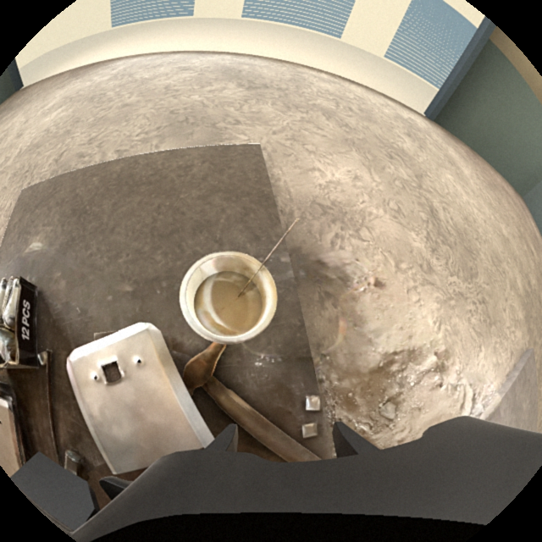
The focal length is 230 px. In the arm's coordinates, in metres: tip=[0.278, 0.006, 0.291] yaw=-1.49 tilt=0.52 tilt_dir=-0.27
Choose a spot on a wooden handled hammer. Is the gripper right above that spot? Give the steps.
Wooden handled hammer: at (203, 374)
Going straight down, the gripper lands at: (248, 394)
Offset right in the image ≈ -0.061 m
Offset up in the image ≈ 0.026 m
Image right, in the arm's axes = (cos(yaw), sin(yaw)) = (cos(-1.49), sin(-1.49)) = (0.081, -0.997)
Image up, in the arm's axes = (-sin(yaw), cos(yaw)) = (0.997, 0.081)
Move = offset right * image right + offset up * image up = -0.061 * (0.081, -0.997) + 0.026 * (0.997, 0.081) = (0.021, 0.063) m
New position = tip + move = (0.278, 0.006) + (0.021, 0.063) = (0.299, 0.069) m
Distance to move = sqrt(0.021^2 + 0.063^2) = 0.066 m
Lined up (within 0.02 m)? 0.066 >= 0.02, so no
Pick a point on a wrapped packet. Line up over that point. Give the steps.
Wrapped packet: at (15, 282)
Going straight down, the gripper lands at: (248, 394)
Offset right in the image ≈ -0.409 m
Offset up in the image ≈ 0.106 m
Image right, in the arm's axes = (cos(yaw), sin(yaw)) = (cos(-1.49), sin(-1.49)) = (0.081, -0.997)
Image up, in the arm's axes = (-sin(yaw), cos(yaw)) = (0.997, 0.081)
Move = offset right * image right + offset up * image up = -0.409 * (0.081, -0.997) + 0.106 * (0.997, 0.081) = (0.073, 0.416) m
New position = tip + move = (0.278, 0.006) + (0.073, 0.416) = (0.351, 0.422) m
Distance to move = sqrt(0.073^2 + 0.416^2) = 0.422 m
Lined up already (within 0.02 m)? 0.422 >= 0.02, so no
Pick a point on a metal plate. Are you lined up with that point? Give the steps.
Metal plate: at (147, 427)
Going straight down, the gripper lands at: (248, 394)
Offset right in the image ≈ -0.121 m
Offset up in the image ≈ -0.042 m
Image right, in the arm's axes = (cos(yaw), sin(yaw)) = (cos(-1.49), sin(-1.49)) = (0.081, -0.997)
Image up, in the arm's axes = (-sin(yaw), cos(yaw)) = (0.997, 0.081)
Move = offset right * image right + offset up * image up = -0.121 * (0.081, -0.997) + (-0.042) * (0.997, 0.081) = (-0.052, 0.117) m
New position = tip + move = (0.278, 0.006) + (-0.052, 0.117) = (0.226, 0.123) m
Distance to move = sqrt((-0.052)^2 + 0.117^2) = 0.128 m
Lined up (within 0.02 m)? 0.128 >= 0.02, so no
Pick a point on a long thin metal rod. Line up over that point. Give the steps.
Long thin metal rod: at (47, 351)
Going straight down, the gripper lands at: (248, 394)
Offset right in the image ≈ -0.330 m
Offset up in the image ≈ 0.016 m
Image right, in the arm's axes = (cos(yaw), sin(yaw)) = (cos(-1.49), sin(-1.49)) = (0.081, -0.997)
Image up, in the arm's axes = (-sin(yaw), cos(yaw)) = (0.997, 0.081)
Move = offset right * image right + offset up * image up = -0.330 * (0.081, -0.997) + 0.016 * (0.997, 0.081) = (-0.011, 0.330) m
New position = tip + move = (0.278, 0.006) + (-0.011, 0.330) = (0.267, 0.336) m
Distance to move = sqrt((-0.011)^2 + 0.330^2) = 0.330 m
Lined up already (within 0.02 m)? 0.330 >= 0.02, so no
